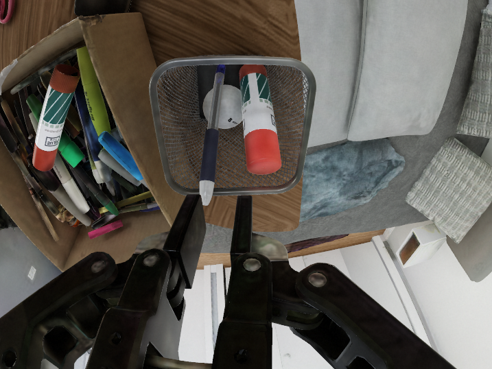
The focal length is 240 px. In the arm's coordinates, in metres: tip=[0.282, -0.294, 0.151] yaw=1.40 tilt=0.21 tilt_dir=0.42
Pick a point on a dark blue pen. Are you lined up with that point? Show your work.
Dark blue pen: at (208, 171)
Going straight down, the gripper lands at: (221, 115)
Error right in the image ≈ -0.010 m
Error up in the image ≈ -0.016 m
Image right, in the arm's axes = (cos(yaw), sin(yaw)) = (cos(1.40), sin(1.40)) = (0.170, 0.985)
Image up, in the arm's axes = (-sin(yaw), cos(yaw)) = (-0.985, 0.170)
Move = error right × image right + error up × image up = -0.010 × (0.170, 0.985) + (-0.016) × (-0.985, 0.170) = (0.014, -0.013) m
Goal = tip + move = (0.282, -0.294) + (0.014, -0.013) = (0.296, -0.307) m
Length of the move = √(0.014² + (-0.013)²) = 0.019 m
Lined up (within 0.02 m)? 0.019 < 0.02, so yes
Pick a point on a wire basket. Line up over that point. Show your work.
Wire basket: at (208, 73)
Going straight down, the gripper lands at: (221, 115)
Error right in the image ≈ -0.013 m
Error up in the image ≈ 0.030 m
Image right, in the arm's axes = (cos(yaw), sin(yaw)) = (cos(1.40), sin(1.40)) = (0.170, 0.985)
Image up, in the arm's axes = (-sin(yaw), cos(yaw)) = (-0.985, 0.170)
Move = error right × image right + error up × image up = -0.013 × (0.170, 0.985) + 0.030 × (-0.985, 0.170) = (-0.032, -0.008) m
Goal = tip + move = (0.282, -0.294) + (-0.032, -0.008) = (0.250, -0.302) m
Length of the move = √((-0.032)² + (-0.008)²) = 0.033 m
Lined up before moving (within 0.02 m)? 0.033 ≥ 0.02, so no
